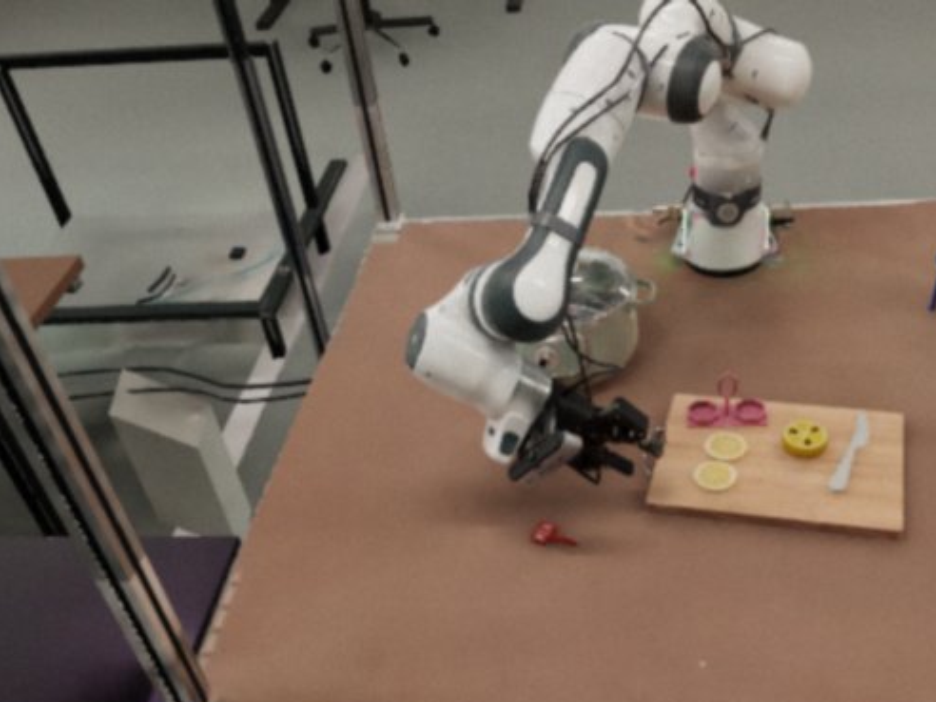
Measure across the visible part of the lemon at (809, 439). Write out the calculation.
Physical size ≈ 6.5 cm
Edges: (781, 439), (829, 439)
Size in pixels = 829 − 781 = 48 px
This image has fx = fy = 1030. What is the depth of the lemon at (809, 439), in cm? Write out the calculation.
Distance from the camera = focal length × physical size / size in pixels = 1030 × 6.5 / 48 = 139.5 cm
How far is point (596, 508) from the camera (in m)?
1.43
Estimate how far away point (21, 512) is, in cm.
266.6
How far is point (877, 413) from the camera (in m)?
1.50
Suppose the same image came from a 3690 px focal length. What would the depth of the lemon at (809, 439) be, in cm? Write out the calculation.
Distance from the camera = focal length × physical size / size in pixels = 3690 × 6.5 / 48 = 499.7 cm
